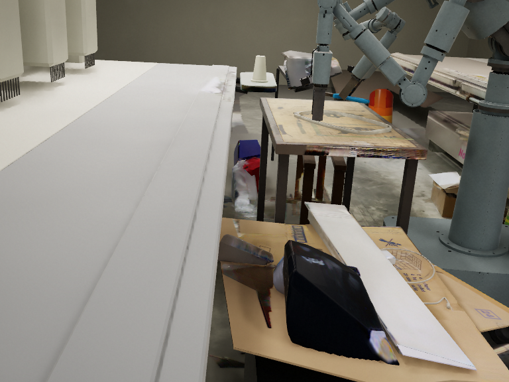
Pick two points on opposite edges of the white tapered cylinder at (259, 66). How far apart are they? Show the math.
Actual size ≈ 12.5 cm
Opposite edges: (259, 55), (259, 82)
Size in pixels = 82 − 55 = 27 px
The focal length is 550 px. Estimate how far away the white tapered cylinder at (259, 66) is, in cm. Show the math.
Distance from the camera = focal length × actual size ÷ size in pixels = 550 × 12.5 ÷ 27 = 254.6 cm
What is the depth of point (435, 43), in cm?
150.6
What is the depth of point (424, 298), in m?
1.26
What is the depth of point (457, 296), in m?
1.29
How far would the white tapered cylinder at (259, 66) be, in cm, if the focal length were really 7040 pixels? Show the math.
Distance from the camera = focal length × actual size ÷ size in pixels = 7040 × 12.5 ÷ 27 = 3259.3 cm
